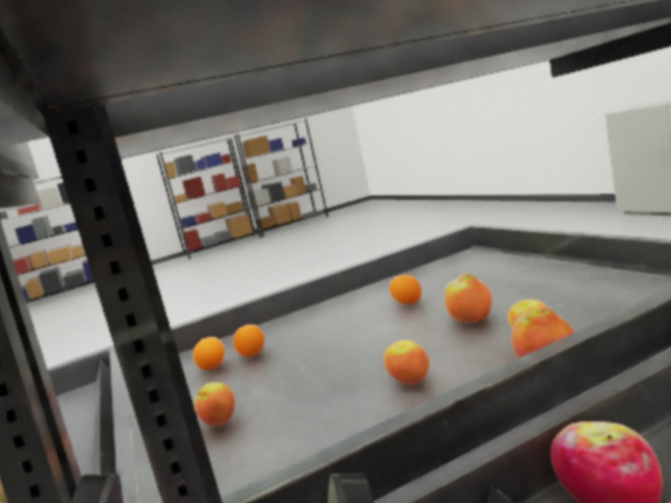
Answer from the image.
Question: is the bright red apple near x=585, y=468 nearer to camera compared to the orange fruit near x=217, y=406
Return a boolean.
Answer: true

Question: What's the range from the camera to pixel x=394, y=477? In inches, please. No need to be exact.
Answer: 25 inches from the camera.

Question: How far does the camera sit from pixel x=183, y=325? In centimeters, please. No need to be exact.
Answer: Somewhere near 117 centimeters.

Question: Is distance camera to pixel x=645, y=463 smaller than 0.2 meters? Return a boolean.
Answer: false

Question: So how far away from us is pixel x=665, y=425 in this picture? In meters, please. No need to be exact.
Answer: 0.69 meters from the camera.

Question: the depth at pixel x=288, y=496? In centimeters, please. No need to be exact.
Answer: It's roughly 56 centimeters from the lens.

